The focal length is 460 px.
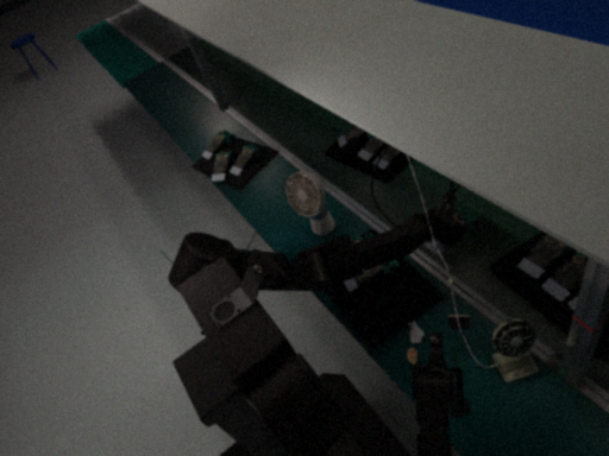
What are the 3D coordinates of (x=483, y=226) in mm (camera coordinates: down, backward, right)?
(-6, -1437, 565)

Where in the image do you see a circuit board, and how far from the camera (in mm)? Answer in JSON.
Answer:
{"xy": [220, 138], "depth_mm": 2113}

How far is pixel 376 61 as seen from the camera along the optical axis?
1254 millimetres

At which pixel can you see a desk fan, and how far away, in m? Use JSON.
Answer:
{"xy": [513, 331], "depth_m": 1.010}

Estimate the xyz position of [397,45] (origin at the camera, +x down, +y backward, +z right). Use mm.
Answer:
(-512, -1277, 262)

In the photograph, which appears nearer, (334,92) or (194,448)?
(334,92)

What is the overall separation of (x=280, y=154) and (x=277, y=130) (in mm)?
196

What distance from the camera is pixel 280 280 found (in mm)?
805

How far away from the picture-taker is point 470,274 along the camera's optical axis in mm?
1335

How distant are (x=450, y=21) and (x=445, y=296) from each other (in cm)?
77.9

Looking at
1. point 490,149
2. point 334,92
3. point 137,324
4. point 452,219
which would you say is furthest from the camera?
point 137,324

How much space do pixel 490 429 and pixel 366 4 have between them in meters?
1.32

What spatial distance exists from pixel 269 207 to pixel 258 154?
12.68 inches

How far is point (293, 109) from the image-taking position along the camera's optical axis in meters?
2.20

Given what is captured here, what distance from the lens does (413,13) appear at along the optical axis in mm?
1379

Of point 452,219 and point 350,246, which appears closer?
point 452,219

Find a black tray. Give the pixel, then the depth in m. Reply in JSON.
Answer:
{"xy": [384, 302], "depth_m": 1.339}

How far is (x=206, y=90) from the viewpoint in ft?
8.48

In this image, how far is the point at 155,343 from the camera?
2.39 m

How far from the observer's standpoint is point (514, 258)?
4.319 ft
